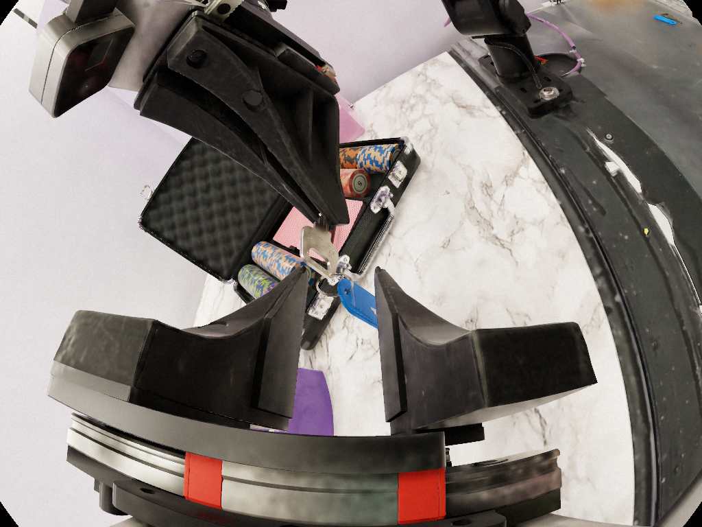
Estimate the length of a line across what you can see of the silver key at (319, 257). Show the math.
Physical span ≈ 2.7 cm
Edge pixels: (309, 225), (327, 279)
Span in pixels = √((327 - 309)² + (279 - 225)²) = 57 px
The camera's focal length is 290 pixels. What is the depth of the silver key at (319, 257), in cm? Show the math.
Depth = focal length · physical span / span in pixels = 290 · 2.7 / 57 = 13.7 cm
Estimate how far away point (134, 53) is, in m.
0.086
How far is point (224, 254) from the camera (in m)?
0.460
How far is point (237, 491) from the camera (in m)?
0.023
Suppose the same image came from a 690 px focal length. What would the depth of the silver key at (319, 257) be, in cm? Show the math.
Depth = focal length · physical span / span in pixels = 690 · 2.7 / 57 = 32.7 cm
